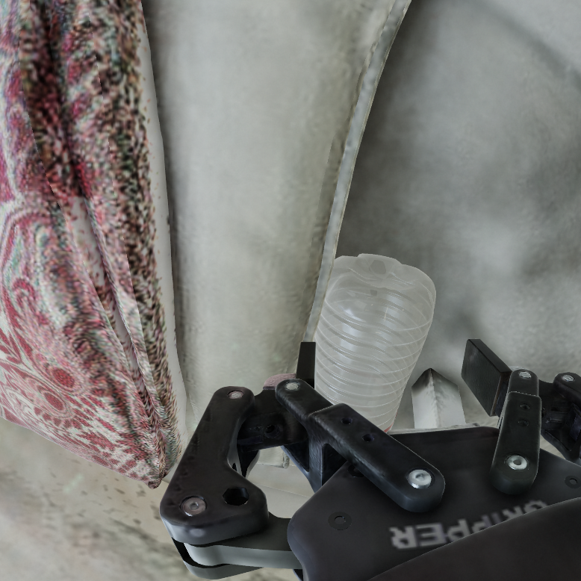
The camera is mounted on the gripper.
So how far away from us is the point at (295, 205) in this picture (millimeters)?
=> Depth: 121 millimeters.
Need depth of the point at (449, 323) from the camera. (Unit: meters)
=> 0.219 meters.
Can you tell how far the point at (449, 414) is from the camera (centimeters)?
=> Approximately 21.2 centimeters.
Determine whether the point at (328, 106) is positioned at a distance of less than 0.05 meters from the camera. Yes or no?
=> No
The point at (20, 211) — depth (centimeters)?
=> I'd say 8.3 centimeters.
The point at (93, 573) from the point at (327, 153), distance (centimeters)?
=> Roughly 33.9 centimeters in a straight line.
